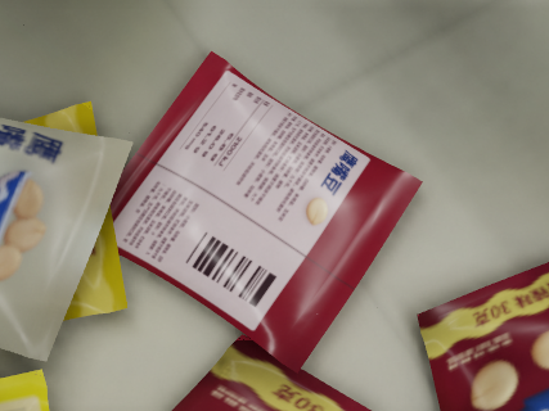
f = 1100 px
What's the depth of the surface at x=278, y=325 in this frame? around 47cm
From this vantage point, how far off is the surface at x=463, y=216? around 50cm
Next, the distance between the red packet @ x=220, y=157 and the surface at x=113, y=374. around 10cm
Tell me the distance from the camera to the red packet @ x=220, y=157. around 49cm
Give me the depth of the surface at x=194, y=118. around 50cm
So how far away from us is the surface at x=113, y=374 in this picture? around 47cm
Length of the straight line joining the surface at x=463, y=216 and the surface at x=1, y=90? around 22cm
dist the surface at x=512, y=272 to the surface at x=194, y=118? around 16cm
